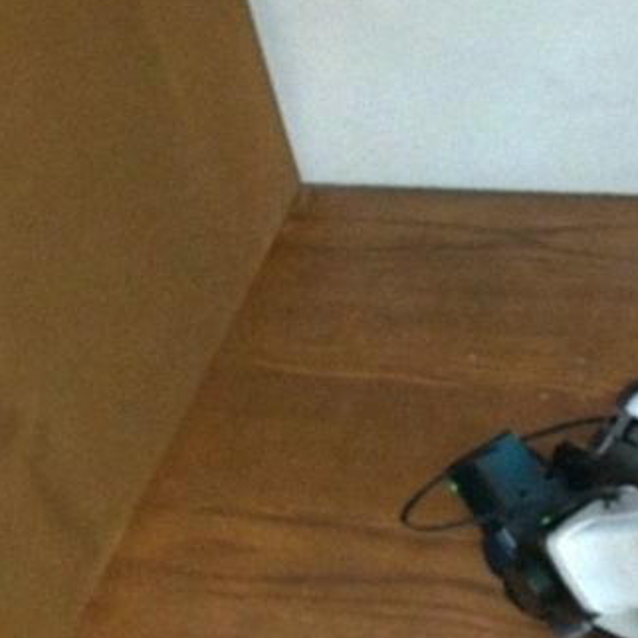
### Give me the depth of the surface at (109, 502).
95.2 cm

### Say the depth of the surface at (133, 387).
97.9 cm

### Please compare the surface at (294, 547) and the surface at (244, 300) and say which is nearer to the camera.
the surface at (294, 547)

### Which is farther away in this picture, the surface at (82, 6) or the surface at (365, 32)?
the surface at (365, 32)

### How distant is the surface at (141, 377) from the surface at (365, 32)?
49.0 cm

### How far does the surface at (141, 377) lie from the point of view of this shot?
99.1 cm

